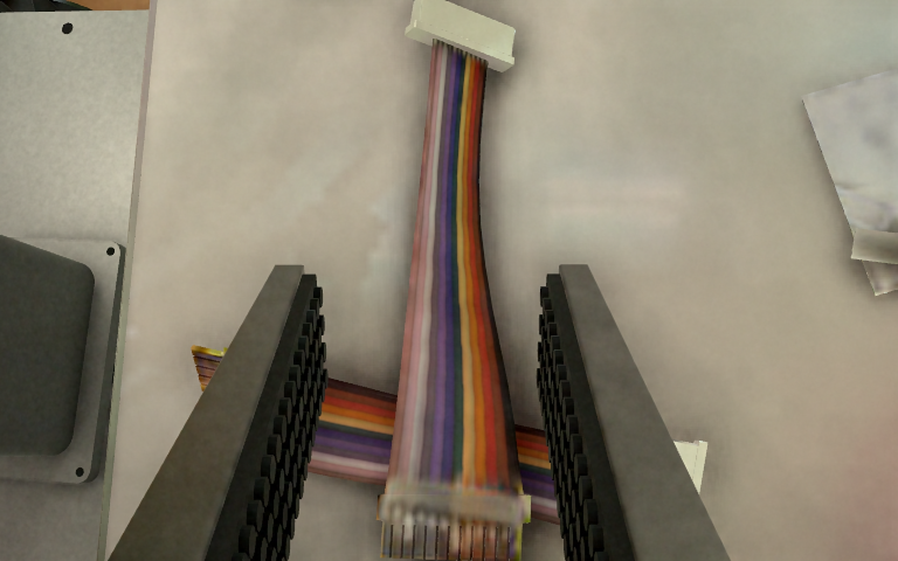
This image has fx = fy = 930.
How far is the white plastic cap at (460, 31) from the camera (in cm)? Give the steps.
Real size ≈ 2.1 cm
Opposite edges: (411, 13), (511, 50)
Size in pixels = √((511 - 411)² + (50 - 13)²) = 107 px
Depth = focal length × real size / size in pixels = 930 × 2.1 / 107 = 18.3 cm
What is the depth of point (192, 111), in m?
0.201
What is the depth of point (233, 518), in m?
0.090
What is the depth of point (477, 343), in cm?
17.1
